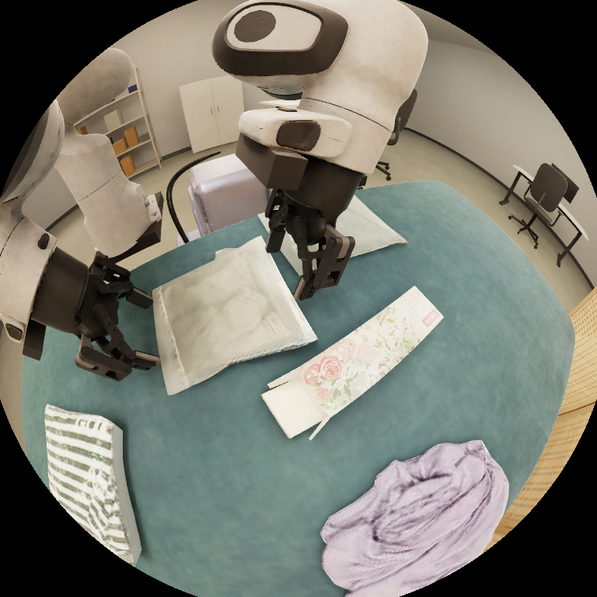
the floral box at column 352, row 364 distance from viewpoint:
201 mm
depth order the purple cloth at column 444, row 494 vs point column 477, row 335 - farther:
point column 477, row 335
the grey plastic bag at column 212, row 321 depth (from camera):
254 mm
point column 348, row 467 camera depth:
179 mm
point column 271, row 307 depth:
260 mm
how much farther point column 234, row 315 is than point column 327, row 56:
174 mm
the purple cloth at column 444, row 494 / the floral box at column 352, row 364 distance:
186 mm
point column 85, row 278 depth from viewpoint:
132 mm
